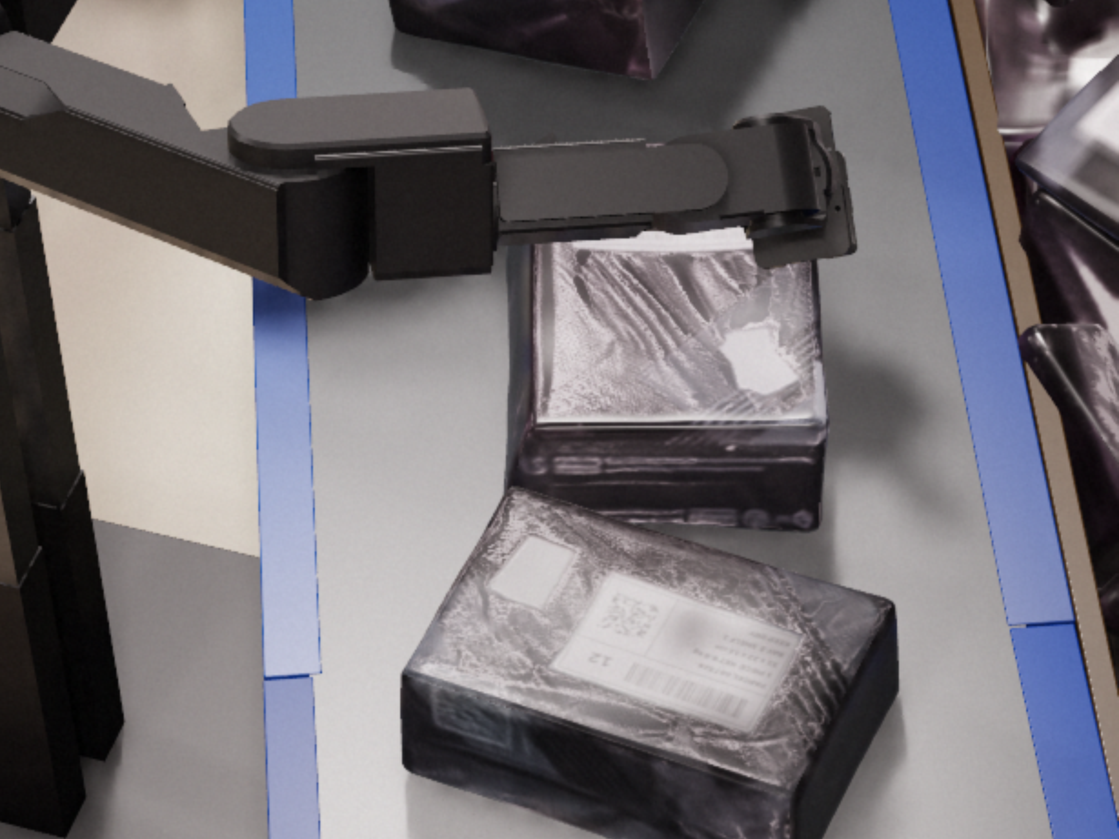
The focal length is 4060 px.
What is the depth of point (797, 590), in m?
2.862
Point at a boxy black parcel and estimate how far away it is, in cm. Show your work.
Position in the image: (695, 696)
Opposite edges: (431, 624), (865, 755)
Apparent size = sqrt((865 - 431)^2 + (755 - 624)^2) = 453 px
Real size: about 31.8 cm
Distance from the camera = focal length * real size / apparent size = 4060 * 31.8 / 453 = 285.0 cm
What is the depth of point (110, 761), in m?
3.783
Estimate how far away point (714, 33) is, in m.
3.425
